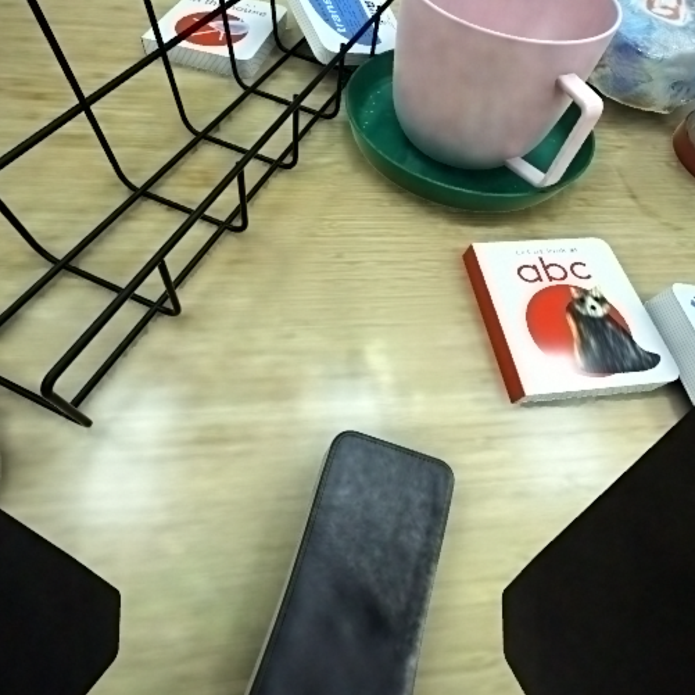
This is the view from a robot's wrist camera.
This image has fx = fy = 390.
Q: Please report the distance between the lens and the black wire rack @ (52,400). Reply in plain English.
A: It's roughly 13.9 centimeters from the lens.
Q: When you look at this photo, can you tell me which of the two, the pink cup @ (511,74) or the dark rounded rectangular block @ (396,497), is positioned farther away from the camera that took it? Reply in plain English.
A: My answer is the pink cup.
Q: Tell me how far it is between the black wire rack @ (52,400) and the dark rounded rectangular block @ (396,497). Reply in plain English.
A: About 12.9 centimeters apart.
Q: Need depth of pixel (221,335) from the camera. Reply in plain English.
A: It's about 20.7 centimeters away.
